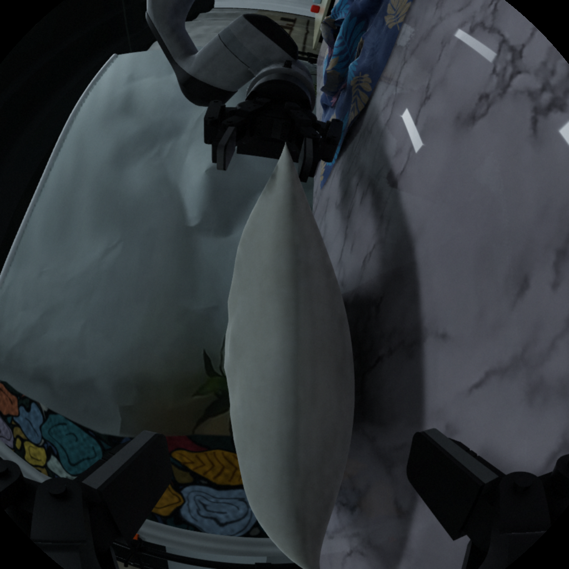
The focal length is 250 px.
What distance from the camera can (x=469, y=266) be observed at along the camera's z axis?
0.103m

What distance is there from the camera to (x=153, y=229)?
26.56 inches

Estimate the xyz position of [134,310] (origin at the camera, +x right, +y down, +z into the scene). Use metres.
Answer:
(-0.407, 0.070, 0.585)

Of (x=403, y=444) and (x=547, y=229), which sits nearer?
(x=547, y=229)

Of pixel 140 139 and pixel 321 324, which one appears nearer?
pixel 321 324

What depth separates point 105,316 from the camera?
22.03 inches

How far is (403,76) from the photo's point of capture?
16.2 centimetres

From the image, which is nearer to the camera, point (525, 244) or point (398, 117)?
point (525, 244)

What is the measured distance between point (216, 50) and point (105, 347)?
689mm

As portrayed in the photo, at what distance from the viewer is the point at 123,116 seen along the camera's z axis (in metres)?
0.700

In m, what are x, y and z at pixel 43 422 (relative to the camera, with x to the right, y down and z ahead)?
(-0.673, 0.384, 0.377)

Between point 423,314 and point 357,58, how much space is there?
41.9cm

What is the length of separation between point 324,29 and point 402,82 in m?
0.404

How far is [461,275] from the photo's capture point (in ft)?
0.357

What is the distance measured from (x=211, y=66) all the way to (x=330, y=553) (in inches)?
23.99

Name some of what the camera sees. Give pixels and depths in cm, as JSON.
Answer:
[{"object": "white pillow", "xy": [280, 332], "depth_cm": 11.2}]

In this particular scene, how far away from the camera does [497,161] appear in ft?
0.264

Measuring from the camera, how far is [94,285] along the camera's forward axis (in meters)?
0.585
